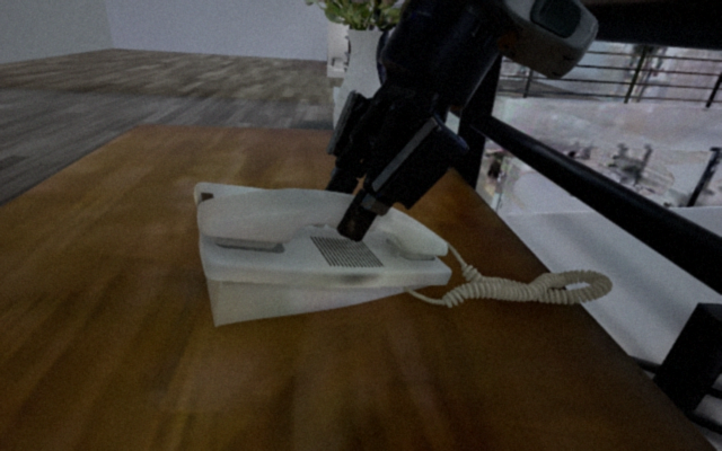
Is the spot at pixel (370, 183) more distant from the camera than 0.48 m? no
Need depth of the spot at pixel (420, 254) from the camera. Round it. 0.34 m
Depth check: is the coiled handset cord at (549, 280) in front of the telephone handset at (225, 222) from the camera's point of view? no
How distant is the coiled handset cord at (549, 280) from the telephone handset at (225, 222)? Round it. 0.28 m
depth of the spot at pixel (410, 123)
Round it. 0.27 m
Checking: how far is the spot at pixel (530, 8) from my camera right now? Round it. 0.24 m
